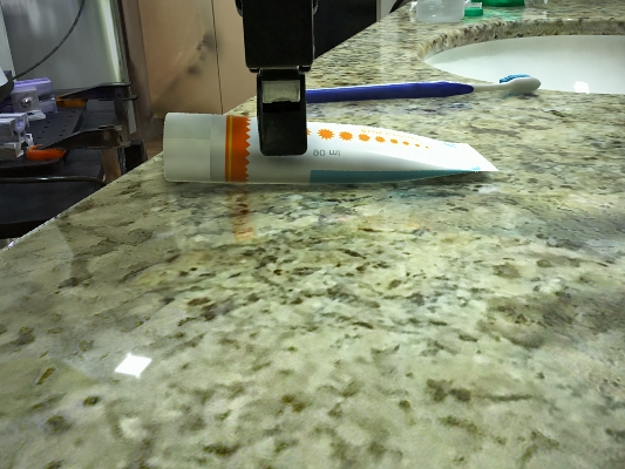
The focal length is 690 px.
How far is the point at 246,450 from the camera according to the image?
16.9cm

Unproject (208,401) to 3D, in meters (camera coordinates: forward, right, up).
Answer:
(0.187, -0.028, -0.045)

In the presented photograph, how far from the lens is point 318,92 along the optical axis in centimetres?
49.4

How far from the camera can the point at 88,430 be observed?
0.582 ft

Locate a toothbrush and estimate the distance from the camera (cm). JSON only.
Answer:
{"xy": [388, 90], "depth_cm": 49.6}

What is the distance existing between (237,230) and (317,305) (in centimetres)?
7.4

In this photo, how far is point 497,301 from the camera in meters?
0.230

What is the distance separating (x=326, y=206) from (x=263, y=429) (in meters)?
0.153

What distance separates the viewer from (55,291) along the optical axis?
249 millimetres

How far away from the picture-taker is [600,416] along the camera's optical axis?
17.6cm

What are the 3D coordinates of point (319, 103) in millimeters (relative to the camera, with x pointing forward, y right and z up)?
(499, 5, 95)

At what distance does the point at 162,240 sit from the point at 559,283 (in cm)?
15.6

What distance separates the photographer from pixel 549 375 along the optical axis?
192 millimetres

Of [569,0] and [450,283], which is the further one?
[569,0]

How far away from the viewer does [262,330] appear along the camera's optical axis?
21.9 centimetres

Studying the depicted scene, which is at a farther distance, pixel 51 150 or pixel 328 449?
pixel 51 150

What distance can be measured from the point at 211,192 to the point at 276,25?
10.1 centimetres
